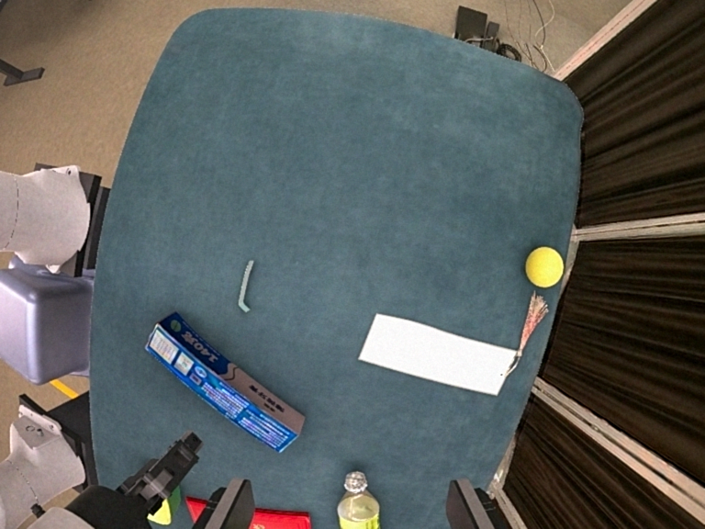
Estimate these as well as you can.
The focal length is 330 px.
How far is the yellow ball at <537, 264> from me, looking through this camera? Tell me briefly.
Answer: Estimated at 367mm.
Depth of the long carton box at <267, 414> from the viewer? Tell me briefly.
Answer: It's about 363mm away.
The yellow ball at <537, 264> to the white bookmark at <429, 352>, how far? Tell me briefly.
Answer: Looks like 182mm.
